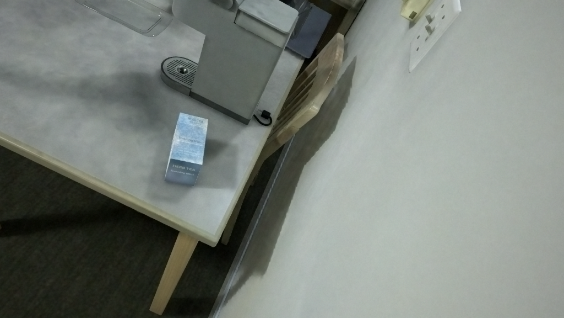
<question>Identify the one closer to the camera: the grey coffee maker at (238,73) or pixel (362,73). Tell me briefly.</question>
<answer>Looks like the grey coffee maker at (238,73).</answer>
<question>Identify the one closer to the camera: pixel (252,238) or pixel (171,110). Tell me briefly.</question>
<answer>Looks like pixel (171,110).</answer>
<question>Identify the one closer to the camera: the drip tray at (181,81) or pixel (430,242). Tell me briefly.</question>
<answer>Looks like pixel (430,242).</answer>
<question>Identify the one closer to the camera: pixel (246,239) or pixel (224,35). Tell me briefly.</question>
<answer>Looks like pixel (224,35).</answer>
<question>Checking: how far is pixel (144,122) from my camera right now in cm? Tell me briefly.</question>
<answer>It's about 82.6 centimetres away.</answer>
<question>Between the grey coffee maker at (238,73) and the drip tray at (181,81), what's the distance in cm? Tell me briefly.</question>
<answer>My estimate is 17.2 centimetres.</answer>
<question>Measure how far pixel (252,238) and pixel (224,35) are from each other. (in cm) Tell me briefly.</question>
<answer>Around 92.0 centimetres.</answer>
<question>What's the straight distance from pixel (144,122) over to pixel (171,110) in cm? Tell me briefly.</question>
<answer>Around 7.8 centimetres.</answer>
